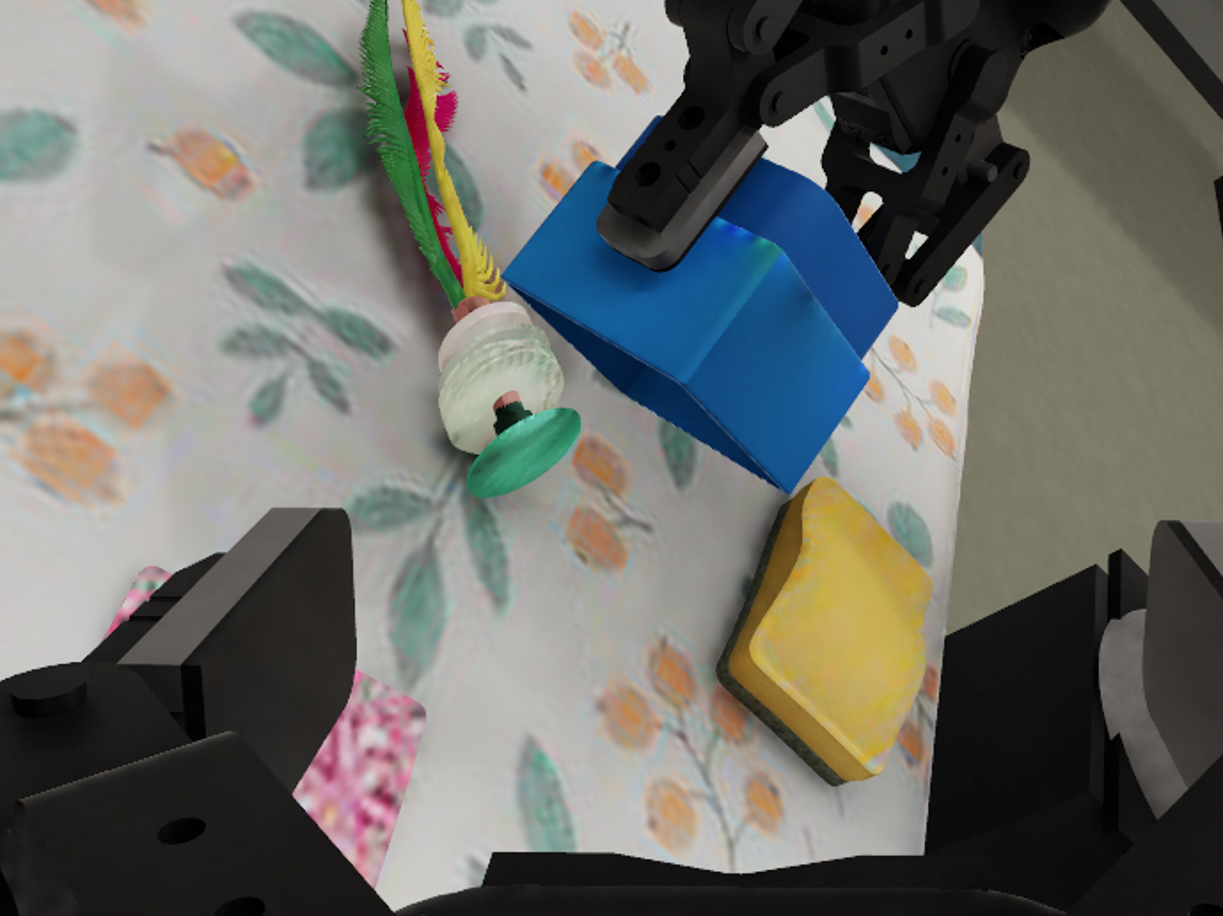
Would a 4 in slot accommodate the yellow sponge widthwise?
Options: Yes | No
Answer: Yes
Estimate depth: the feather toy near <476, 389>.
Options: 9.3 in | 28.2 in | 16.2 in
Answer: 16.2 in
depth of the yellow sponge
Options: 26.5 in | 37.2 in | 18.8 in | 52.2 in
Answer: 18.8 in
